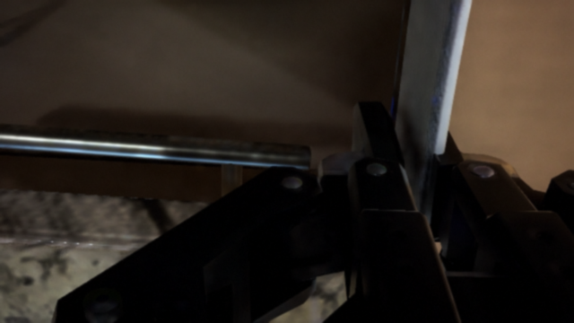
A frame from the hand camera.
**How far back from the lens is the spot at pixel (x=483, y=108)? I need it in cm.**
17.4 cm

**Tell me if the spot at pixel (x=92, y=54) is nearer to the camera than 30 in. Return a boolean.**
true

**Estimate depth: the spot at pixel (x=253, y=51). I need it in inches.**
21.1 in

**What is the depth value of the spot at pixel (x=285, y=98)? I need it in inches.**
17.6 in

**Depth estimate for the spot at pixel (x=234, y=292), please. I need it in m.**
0.109 m

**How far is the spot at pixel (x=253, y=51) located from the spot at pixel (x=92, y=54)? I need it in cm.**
13.6 cm

